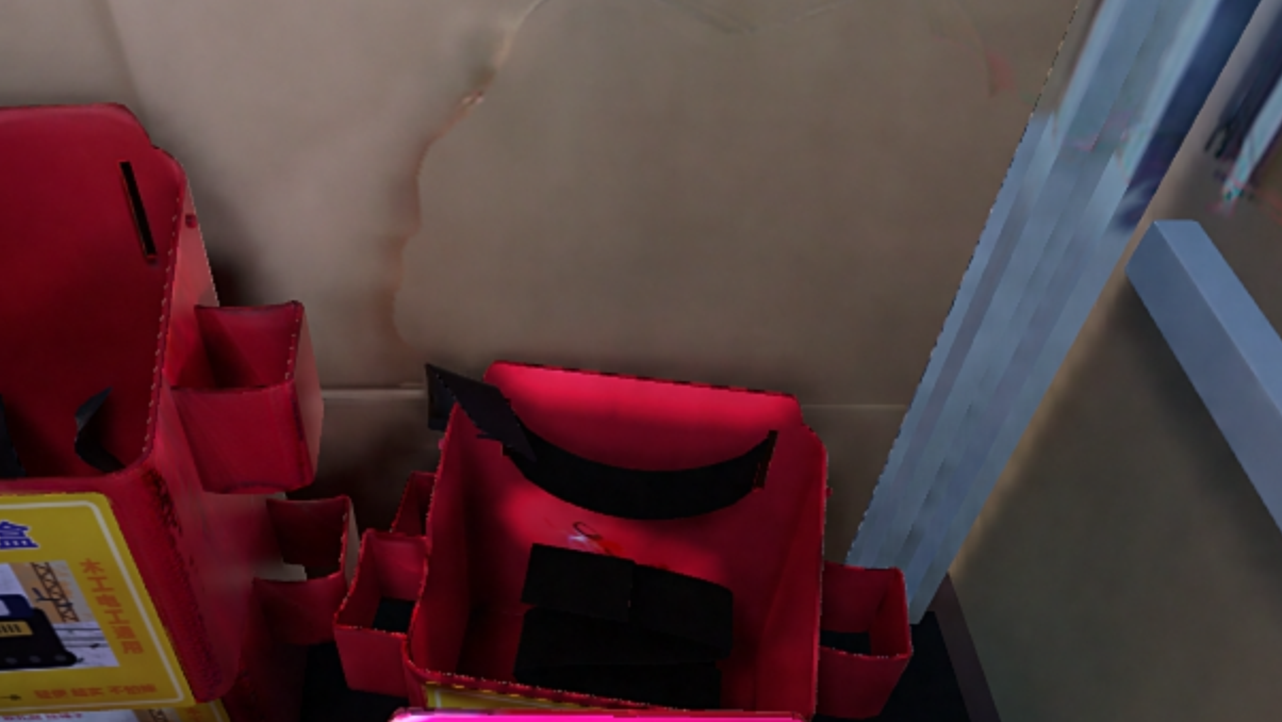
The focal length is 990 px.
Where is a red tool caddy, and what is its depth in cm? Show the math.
Position in the image: (24, 593)
Edge pixels: (0, 106), (19, 715)
Size in the image = sqrt((19 - 0)**2 + (715 - 106)**2) = 609 px
Real size ~ 19.9 cm
Distance = focal length * real size / size in the image = 990 * 19.9 / 609 = 32.3 cm
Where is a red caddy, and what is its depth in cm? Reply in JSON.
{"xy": [650, 542], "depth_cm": 45.3}
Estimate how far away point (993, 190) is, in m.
0.34
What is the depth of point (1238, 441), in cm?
29.3
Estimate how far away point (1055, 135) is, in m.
0.31
